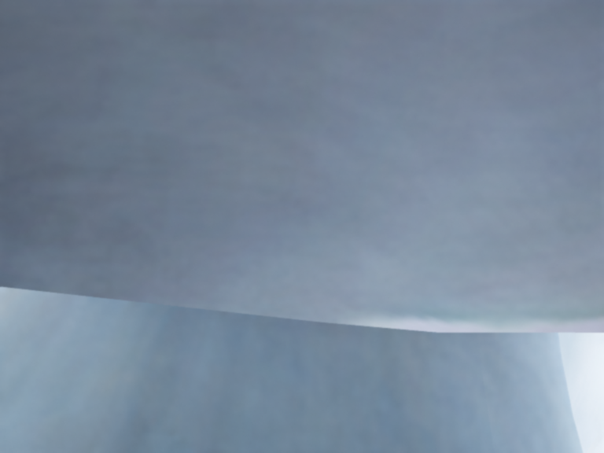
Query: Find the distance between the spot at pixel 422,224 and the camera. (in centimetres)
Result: 6.4 cm
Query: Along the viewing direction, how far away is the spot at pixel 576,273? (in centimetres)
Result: 6.7 cm
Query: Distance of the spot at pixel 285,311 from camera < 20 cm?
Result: yes
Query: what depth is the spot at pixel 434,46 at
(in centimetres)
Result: 5.2 cm
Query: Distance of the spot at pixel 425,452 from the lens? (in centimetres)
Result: 14.0 cm
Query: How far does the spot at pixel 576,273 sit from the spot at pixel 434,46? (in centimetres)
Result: 2.9 cm
